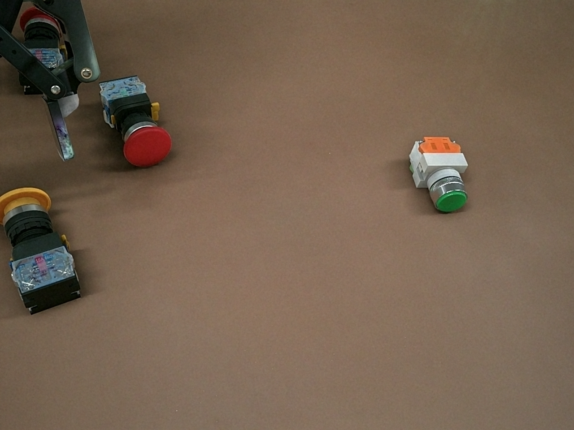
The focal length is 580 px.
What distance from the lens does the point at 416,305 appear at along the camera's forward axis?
0.42 meters

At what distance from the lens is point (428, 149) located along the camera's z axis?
1.595 ft

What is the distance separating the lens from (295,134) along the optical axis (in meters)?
0.52

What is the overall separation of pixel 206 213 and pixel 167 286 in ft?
0.23

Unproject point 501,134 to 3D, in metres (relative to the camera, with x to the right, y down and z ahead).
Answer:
(0.208, -0.078, 0.559)

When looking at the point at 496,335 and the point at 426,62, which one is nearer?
the point at 496,335

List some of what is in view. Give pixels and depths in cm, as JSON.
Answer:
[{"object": "button", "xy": [38, 284], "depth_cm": 35.9}]

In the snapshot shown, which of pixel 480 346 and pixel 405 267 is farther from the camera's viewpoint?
pixel 405 267

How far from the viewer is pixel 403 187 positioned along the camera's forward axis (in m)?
0.50

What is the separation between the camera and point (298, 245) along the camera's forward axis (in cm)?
44.2

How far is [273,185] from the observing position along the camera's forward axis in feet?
1.56

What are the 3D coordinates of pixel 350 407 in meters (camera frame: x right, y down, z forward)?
(0.041, 0.124, 0.370)

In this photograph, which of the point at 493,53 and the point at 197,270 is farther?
the point at 493,53

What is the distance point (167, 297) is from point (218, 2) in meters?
0.37

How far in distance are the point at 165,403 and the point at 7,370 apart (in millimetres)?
98

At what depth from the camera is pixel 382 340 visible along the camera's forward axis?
40.3cm

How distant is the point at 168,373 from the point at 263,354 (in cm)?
6.2

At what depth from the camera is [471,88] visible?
0.60m
